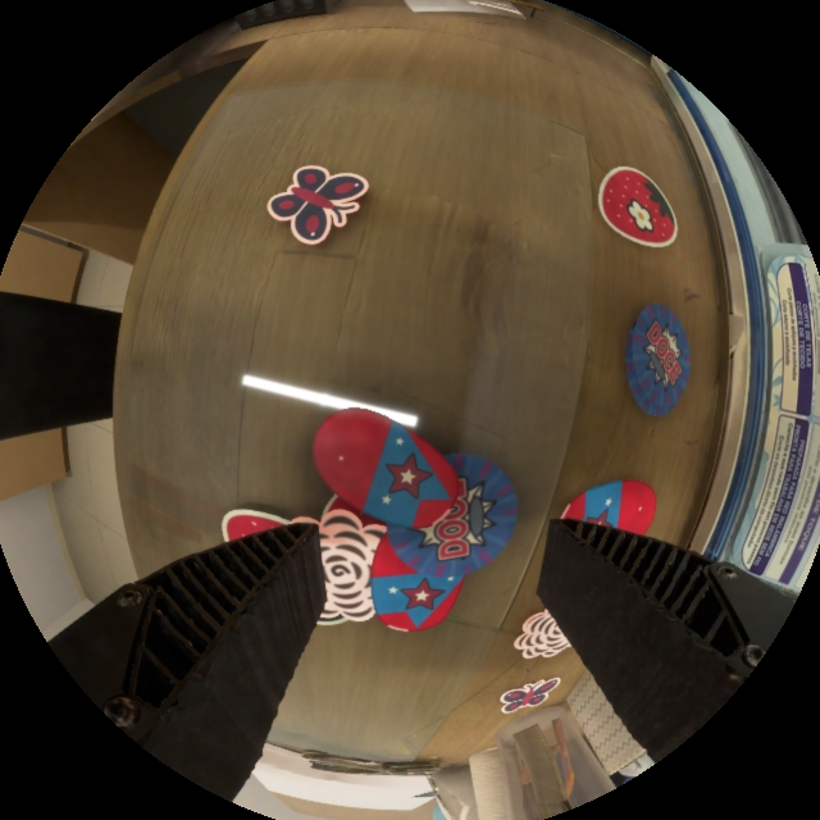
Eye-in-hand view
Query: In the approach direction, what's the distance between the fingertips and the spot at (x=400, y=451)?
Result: 1.0 in
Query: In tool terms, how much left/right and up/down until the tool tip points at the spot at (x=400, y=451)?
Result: Left: 0.4 in / up: 1.1 in
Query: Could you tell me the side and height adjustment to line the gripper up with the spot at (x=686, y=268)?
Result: Right: 6.1 in / up: 4.9 in
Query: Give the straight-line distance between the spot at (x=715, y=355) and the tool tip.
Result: 7.9 in
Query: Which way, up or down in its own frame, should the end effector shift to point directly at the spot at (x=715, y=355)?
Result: Up
